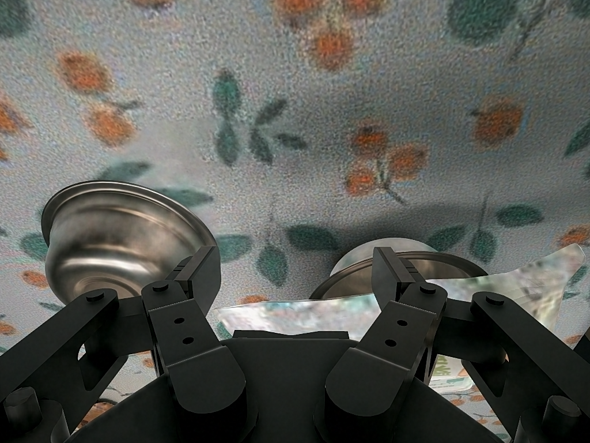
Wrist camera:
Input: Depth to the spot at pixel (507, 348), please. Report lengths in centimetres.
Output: 8.3
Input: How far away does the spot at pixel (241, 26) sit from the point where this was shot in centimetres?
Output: 15.6
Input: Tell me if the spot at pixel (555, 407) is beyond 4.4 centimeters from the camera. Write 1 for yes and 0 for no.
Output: 1
